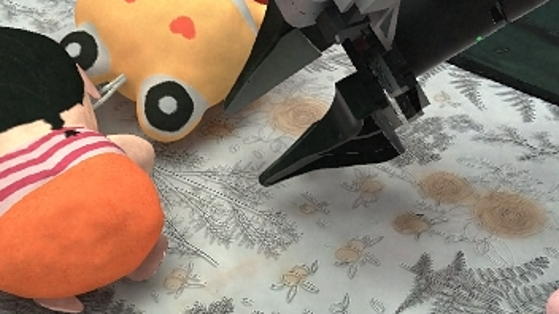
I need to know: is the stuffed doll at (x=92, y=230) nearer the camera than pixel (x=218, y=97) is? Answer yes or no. yes
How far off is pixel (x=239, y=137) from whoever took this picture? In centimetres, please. 75.2 centimetres
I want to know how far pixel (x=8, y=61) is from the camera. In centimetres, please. 64.6 centimetres
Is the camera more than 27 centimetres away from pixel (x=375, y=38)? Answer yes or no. yes
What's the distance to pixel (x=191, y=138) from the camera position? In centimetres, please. 75.0 centimetres
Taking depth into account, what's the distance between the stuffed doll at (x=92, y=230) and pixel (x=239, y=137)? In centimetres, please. 17.1 centimetres
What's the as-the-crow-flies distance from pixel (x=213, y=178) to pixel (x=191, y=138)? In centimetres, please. 4.1 centimetres
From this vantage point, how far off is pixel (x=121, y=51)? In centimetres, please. 72.4 centimetres
